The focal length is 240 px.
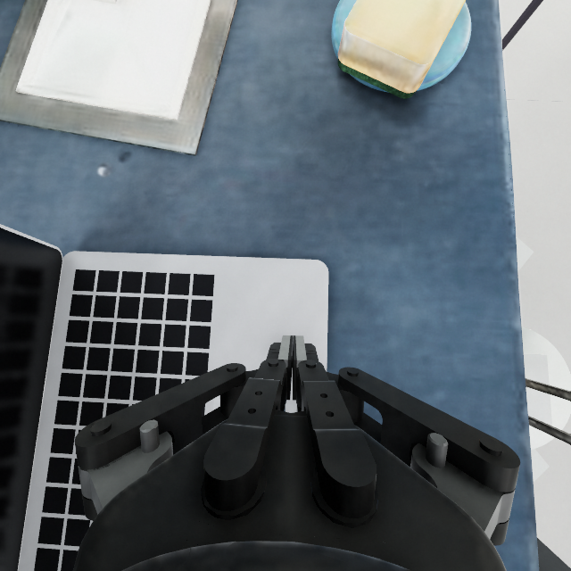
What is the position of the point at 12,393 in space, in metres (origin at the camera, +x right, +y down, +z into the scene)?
(-0.165, 0.066, 0.143)

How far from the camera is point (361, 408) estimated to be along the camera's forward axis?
0.333 ft

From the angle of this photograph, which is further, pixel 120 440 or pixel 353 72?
pixel 353 72

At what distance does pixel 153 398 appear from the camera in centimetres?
8.5

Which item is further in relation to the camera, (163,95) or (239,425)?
(163,95)

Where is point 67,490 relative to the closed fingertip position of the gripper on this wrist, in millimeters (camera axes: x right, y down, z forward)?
(-156, 99, 15)

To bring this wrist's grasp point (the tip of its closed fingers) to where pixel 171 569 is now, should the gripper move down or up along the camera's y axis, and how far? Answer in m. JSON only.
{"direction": "up", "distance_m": 0.016}

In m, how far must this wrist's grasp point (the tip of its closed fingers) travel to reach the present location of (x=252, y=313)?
0.045

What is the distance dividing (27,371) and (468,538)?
23.0cm

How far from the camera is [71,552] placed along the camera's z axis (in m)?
0.160

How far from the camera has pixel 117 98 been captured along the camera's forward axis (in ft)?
0.661

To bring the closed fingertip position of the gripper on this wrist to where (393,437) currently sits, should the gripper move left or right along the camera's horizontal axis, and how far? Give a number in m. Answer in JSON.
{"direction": "right", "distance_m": 0.034}

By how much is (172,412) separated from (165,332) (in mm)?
107

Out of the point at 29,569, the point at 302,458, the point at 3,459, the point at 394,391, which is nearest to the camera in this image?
the point at 302,458

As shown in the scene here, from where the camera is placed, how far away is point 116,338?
6.89 inches

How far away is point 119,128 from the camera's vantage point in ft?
0.662

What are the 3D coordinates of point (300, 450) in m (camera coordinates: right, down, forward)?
(0.004, 0.046, 0.065)

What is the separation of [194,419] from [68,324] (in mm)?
159

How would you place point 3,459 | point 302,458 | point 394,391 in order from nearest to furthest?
point 302,458 < point 394,391 < point 3,459

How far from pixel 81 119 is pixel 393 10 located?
260 millimetres

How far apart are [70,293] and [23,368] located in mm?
55

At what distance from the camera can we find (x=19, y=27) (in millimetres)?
216

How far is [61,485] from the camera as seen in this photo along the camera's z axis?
0.541ft

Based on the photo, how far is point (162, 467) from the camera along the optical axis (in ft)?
0.197

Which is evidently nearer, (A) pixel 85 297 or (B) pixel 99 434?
(B) pixel 99 434

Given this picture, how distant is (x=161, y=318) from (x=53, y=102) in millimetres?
217

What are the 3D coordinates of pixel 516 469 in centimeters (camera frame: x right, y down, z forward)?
(5.9, 4.7, 6.0)
